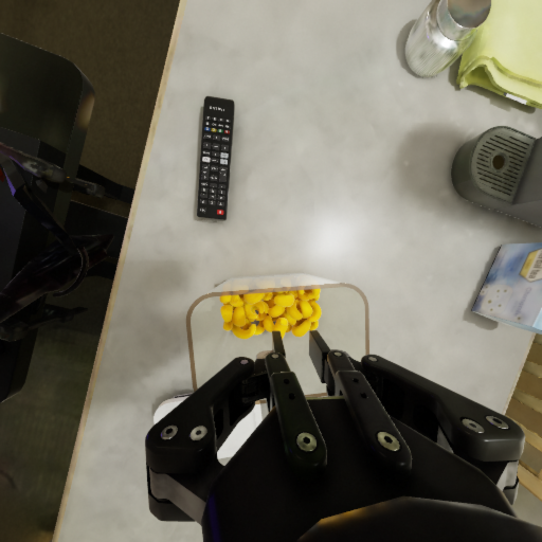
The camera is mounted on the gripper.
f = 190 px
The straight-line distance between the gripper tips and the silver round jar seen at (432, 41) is 0.438 m.
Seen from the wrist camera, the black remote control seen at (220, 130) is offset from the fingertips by 0.087 m left.
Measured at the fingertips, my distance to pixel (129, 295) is 0.277 m.
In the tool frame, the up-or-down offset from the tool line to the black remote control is 0.243 m up.
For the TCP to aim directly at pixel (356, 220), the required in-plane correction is 0.125 m right and 0.128 m up.
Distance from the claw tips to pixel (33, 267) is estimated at 0.406 m.
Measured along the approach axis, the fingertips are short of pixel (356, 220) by 0.164 m.
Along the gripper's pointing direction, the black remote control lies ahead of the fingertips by 0.130 m.
